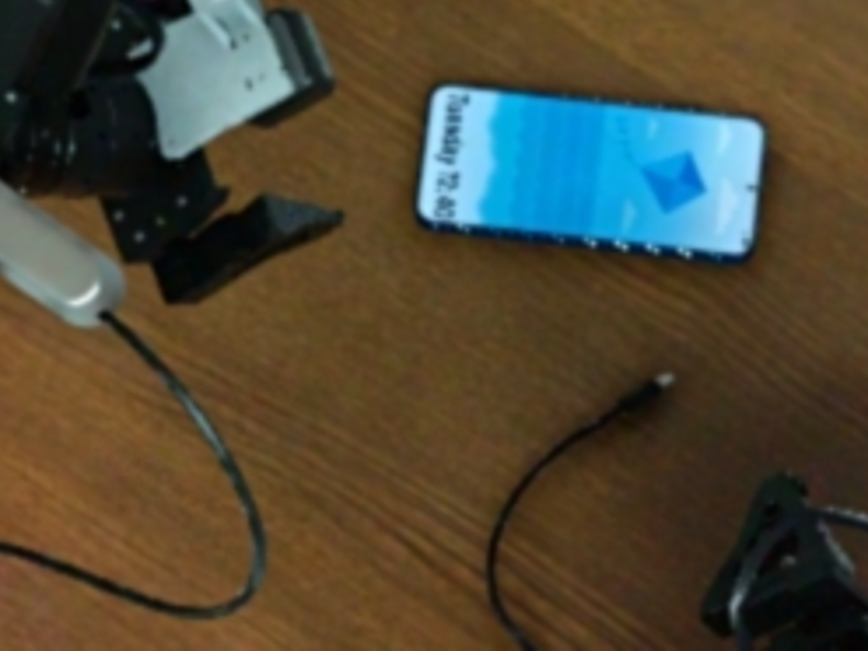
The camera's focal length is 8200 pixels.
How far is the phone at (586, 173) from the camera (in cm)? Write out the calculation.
Real size ≈ 15.8 cm
Endpoints: (420, 155), (762, 193)
Size in pixels = √((762 - 420)² + (193 - 155)²) = 344 px
Distance = focal length · real size / size in pixels = 8200 · 15.8 / 344 = 376.6 cm
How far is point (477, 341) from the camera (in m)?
3.72
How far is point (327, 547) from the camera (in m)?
3.67
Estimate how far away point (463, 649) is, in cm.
364.7
